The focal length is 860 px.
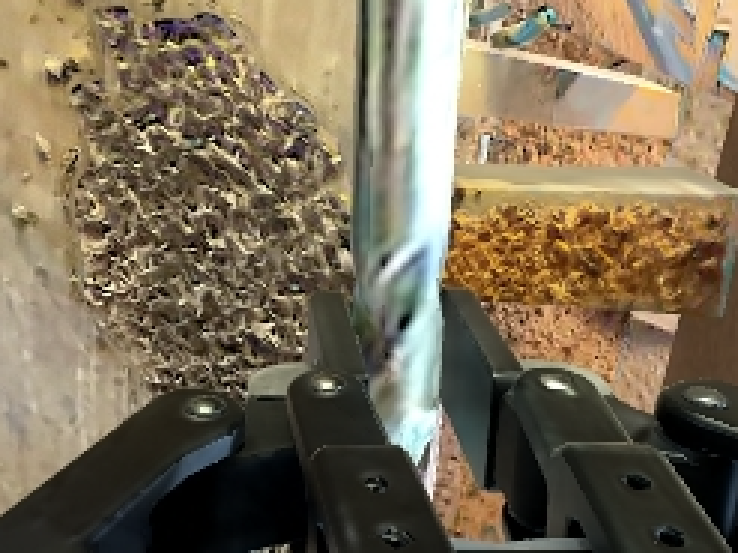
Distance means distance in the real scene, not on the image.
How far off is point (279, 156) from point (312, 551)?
0.604 ft

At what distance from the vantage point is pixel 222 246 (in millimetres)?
281

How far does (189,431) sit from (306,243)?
17.6 centimetres

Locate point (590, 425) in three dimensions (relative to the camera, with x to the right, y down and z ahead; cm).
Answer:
(2.7, 1.9, 12.2)

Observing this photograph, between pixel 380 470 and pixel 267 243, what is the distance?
189mm

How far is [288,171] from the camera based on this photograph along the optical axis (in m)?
0.277

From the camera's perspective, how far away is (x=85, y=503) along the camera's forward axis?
9.8cm

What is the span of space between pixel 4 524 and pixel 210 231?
0.626 feet

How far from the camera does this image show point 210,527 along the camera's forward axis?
12.0 cm

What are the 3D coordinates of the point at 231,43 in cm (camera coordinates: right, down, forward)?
(-4.5, -7.3, 26.1)

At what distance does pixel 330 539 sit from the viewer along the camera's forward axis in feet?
0.309

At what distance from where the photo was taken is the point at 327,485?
0.099m

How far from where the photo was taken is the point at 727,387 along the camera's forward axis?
0.133m

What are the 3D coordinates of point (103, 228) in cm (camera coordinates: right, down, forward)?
(-9.1, -1.6, 27.7)

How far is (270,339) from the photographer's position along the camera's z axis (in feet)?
0.967

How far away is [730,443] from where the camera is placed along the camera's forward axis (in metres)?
0.123
